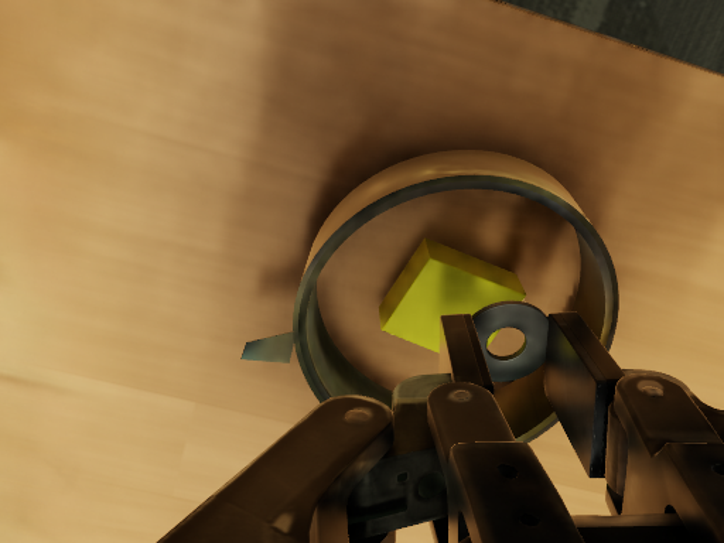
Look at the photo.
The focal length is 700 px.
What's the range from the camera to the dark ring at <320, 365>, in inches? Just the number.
7.6
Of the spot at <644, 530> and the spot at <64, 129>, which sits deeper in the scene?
spot at <64, 129>
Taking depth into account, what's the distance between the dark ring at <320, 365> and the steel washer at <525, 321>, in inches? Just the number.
2.3
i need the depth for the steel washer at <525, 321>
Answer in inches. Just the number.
6.5
